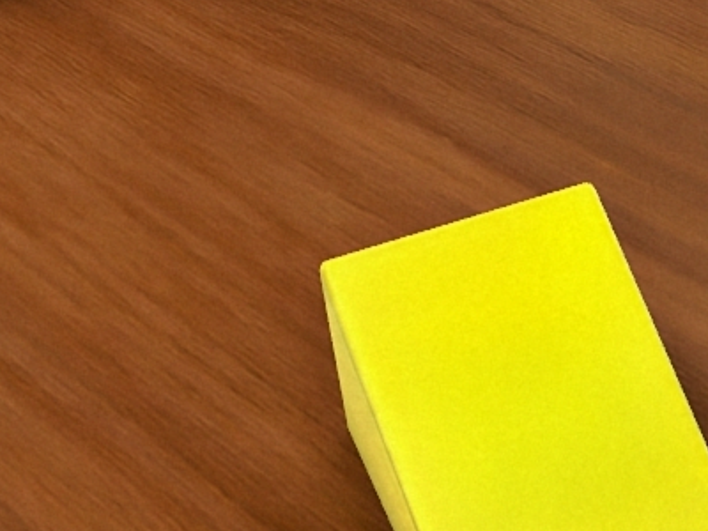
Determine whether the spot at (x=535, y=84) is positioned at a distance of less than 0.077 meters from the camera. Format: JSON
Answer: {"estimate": false}
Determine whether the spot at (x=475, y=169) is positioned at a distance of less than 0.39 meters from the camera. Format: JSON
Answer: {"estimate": true}
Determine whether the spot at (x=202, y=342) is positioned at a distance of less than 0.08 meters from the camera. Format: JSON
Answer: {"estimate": false}
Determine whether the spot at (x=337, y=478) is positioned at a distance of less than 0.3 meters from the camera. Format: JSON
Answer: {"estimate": true}
